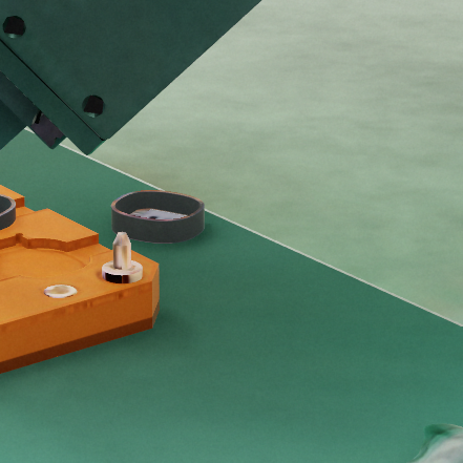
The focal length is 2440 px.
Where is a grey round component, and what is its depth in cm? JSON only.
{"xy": [183, 222], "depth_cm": 75.7}
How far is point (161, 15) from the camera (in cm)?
57.0
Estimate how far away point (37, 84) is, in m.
0.58
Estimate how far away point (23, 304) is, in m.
0.68
